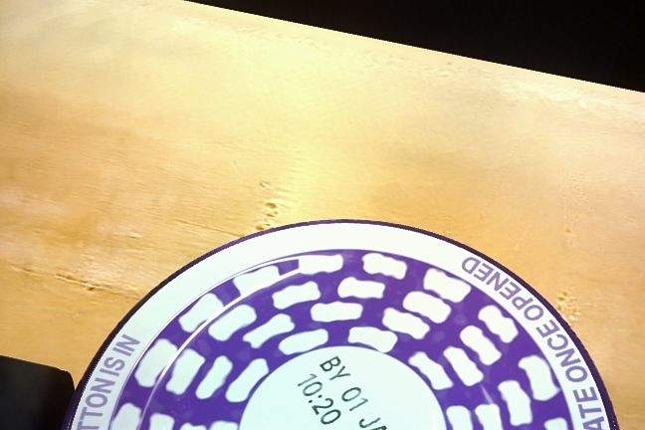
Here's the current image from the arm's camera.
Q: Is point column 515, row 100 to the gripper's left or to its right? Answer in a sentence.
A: Point column 515, row 100 is positioned to the gripper's right.
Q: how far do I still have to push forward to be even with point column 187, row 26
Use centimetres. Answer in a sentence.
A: To be level with point column 187, row 26, the gripper must still advance 27.0 centimetres.
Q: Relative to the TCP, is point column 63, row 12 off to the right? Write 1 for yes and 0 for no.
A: 0
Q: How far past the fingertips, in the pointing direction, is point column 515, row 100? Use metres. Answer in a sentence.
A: Looking down the gripper's axis, the fingertips are behind point column 515, row 100 by 0.232 metres.
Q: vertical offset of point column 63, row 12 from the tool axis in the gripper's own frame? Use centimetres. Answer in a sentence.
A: For the arm to point straight at point column 63, row 12, its up/down shift in the gripper's frame is 1.5 centimetres down.
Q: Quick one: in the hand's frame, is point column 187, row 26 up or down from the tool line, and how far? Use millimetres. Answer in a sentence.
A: The up/down move of the end effector in its own frame that lines it up with point column 187, row 26 is 19 millimetres down.
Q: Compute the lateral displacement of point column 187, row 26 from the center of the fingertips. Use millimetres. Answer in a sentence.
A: The side offset from the fingertips to point column 187, row 26 works out to 82 millimetres to the left.
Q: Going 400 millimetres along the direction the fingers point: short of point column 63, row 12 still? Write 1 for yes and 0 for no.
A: 0
